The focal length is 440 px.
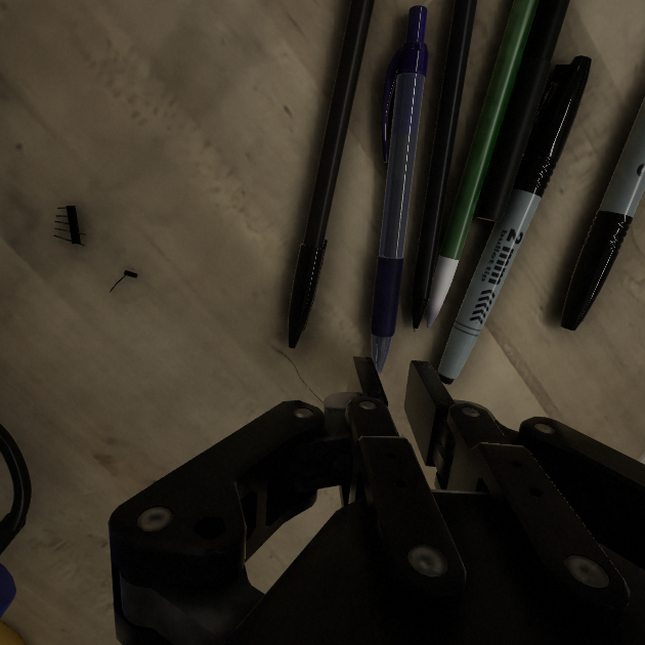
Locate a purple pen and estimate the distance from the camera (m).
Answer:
(407,63), 0.158 m

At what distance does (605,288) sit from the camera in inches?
7.72

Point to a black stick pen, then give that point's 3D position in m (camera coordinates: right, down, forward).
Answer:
[418,299], at (0.041, -0.010, 0.187)

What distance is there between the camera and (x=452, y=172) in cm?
18.0

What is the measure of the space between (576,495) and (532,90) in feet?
0.453

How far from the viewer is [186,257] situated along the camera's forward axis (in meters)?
0.186

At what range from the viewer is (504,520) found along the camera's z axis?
0.285 ft

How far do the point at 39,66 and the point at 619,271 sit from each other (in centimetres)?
25.0

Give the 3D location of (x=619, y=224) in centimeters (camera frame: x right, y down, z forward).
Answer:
(11.9, -3.9, 17.5)

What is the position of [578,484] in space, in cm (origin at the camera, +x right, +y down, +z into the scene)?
(6.7, 4.3, 11.5)

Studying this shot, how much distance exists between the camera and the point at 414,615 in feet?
0.209

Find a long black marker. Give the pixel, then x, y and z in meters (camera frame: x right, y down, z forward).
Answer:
(545,50), at (0.080, -0.098, 0.158)

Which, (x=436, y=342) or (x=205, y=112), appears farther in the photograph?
(x=436, y=342)

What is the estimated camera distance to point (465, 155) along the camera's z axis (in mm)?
178

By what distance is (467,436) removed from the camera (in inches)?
4.37

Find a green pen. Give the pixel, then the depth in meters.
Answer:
(519, 9), 0.157 meters

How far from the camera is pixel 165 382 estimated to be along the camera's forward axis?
201mm

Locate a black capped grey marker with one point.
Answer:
[475, 311]

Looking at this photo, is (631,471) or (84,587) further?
(84,587)

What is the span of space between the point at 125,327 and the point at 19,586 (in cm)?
15.9

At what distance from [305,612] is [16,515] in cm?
16.6

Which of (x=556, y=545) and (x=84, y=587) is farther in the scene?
(x=84, y=587)
